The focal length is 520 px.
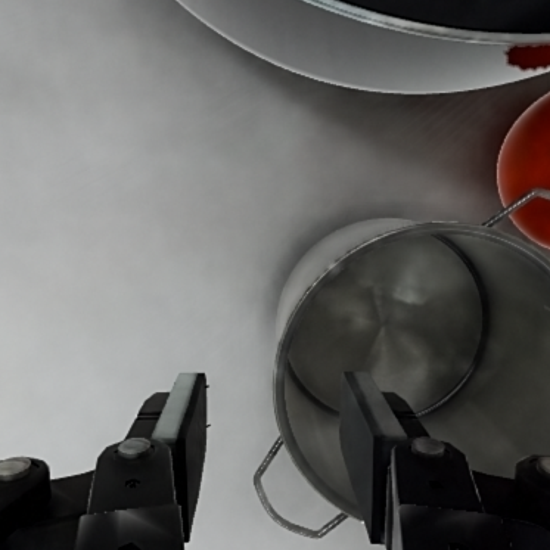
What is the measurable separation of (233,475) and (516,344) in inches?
5.07

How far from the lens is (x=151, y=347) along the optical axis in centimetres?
21.8

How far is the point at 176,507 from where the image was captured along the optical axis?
0.07 m

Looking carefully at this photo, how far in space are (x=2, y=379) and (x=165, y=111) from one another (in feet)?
0.43

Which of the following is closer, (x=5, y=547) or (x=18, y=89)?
(x=5, y=547)

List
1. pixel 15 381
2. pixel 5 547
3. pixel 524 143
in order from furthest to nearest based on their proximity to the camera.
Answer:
pixel 15 381 > pixel 524 143 > pixel 5 547

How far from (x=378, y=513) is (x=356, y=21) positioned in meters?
0.09

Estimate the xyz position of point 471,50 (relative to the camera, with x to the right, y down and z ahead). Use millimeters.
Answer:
(40, -47, 108)

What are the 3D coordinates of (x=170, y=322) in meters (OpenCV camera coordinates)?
(-0.044, 0.020, 0.216)

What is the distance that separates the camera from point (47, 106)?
199 mm

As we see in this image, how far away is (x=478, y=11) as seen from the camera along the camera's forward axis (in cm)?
19.5

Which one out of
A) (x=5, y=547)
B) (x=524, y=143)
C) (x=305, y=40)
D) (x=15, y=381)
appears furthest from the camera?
(x=15, y=381)

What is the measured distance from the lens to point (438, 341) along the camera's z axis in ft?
0.72

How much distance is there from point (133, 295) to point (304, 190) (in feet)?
0.27

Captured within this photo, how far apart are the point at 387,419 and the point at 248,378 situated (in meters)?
0.12

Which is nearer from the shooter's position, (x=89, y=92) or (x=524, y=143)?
(x=524, y=143)

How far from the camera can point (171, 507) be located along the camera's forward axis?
67 millimetres

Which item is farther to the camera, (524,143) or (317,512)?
(317,512)

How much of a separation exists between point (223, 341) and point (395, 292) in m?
0.07

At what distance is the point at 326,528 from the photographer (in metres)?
0.17

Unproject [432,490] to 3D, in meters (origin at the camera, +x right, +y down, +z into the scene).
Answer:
(0.024, 0.032, 0.080)

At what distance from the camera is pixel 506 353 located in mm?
205

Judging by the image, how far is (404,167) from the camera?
20.9cm
